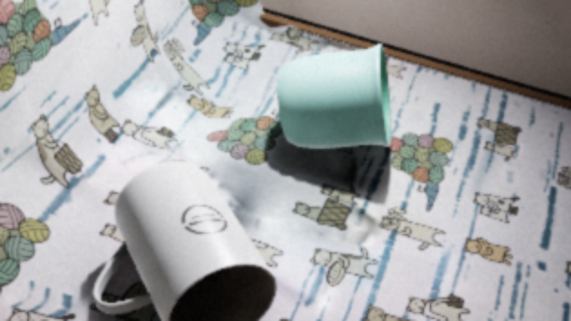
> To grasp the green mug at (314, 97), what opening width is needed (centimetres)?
Edge to edge, the green mug at (314, 97) spans 8 centimeters.
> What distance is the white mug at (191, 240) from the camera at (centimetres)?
Looking through the camera, the white mug at (191, 240) is about 51 centimeters away.
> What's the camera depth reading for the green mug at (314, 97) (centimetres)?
In camera coordinates, the green mug at (314, 97) has a depth of 65 centimeters.
